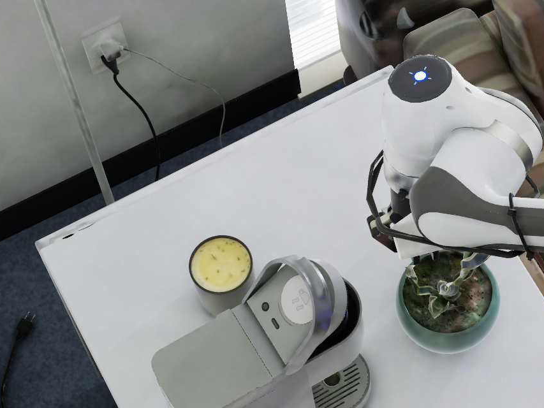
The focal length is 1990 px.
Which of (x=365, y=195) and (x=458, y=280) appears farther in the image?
(x=365, y=195)

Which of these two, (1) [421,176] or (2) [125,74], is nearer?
(1) [421,176]

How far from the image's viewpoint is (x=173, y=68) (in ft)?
11.290

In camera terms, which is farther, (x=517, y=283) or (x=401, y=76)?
(x=517, y=283)

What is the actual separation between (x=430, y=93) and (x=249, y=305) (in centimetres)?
50.8

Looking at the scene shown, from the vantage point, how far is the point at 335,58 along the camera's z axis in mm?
3747

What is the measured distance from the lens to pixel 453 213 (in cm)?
208.7

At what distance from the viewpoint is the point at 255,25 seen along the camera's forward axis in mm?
3451

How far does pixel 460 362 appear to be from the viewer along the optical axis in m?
2.762

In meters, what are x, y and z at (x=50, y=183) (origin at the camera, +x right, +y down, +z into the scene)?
(-0.399, -0.036, 3.576)

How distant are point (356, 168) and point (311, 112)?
0.430 ft

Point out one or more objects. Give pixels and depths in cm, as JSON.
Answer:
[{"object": "black power cord", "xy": [28, 325], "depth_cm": 356.5}, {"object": "gray coffee maker", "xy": [317, 317], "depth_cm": 239.8}]

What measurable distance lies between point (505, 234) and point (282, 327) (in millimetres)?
465

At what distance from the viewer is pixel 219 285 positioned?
107.78 inches

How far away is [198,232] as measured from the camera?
2.881 meters

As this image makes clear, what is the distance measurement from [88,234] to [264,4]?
0.688 m

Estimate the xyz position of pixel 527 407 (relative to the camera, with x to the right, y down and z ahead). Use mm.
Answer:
(351, 279, 2726)

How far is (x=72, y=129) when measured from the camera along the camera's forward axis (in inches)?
135.93
